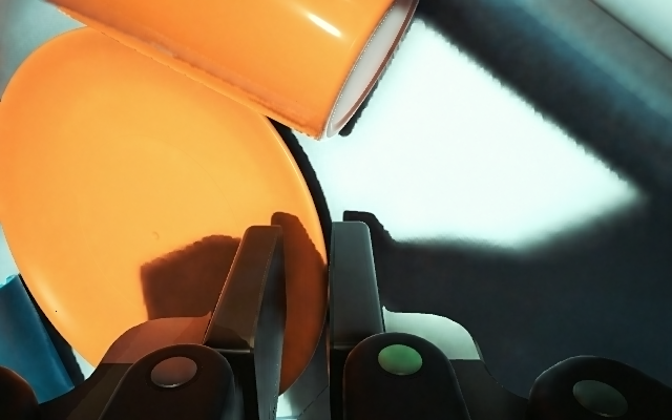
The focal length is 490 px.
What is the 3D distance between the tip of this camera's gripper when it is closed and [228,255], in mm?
27

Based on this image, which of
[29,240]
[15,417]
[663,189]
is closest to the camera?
[15,417]

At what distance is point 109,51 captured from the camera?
0.344 feet

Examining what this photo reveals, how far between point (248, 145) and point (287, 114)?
33mm

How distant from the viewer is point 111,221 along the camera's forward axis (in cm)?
12.7

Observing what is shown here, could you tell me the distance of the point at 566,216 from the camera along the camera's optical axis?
0.086 metres

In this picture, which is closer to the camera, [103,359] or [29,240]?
[103,359]

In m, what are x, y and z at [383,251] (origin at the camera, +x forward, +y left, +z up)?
(0.103, -0.010, -0.009)

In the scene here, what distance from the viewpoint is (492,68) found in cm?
8.2

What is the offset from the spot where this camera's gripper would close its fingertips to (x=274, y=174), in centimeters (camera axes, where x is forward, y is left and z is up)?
(0.3, 0.8, 1.9)

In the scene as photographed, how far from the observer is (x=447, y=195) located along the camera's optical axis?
0.093 meters

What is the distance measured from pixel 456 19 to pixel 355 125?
0.087 ft

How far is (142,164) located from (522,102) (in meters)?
0.084

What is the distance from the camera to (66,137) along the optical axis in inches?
4.85

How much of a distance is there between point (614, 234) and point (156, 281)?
0.105 metres

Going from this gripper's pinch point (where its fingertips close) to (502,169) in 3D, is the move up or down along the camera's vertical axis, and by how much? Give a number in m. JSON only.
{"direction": "up", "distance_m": 0.019}

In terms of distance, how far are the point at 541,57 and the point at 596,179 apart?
23 mm

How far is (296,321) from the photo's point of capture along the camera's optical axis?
0.111m

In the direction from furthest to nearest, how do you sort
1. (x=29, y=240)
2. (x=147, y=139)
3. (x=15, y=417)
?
(x=29, y=240) → (x=147, y=139) → (x=15, y=417)

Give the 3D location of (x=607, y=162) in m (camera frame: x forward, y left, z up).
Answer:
(0.080, -0.044, 0.008)

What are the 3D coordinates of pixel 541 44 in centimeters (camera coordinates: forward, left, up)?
(7.5, -3.1, 2.5)

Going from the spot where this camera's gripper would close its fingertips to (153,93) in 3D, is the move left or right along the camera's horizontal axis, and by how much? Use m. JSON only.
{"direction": "left", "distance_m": 0.035}

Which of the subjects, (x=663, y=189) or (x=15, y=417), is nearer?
(x=15, y=417)

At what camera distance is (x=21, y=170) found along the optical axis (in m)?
0.130

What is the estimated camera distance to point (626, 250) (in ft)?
0.276

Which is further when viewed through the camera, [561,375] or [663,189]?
[663,189]

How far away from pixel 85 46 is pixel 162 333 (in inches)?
2.82
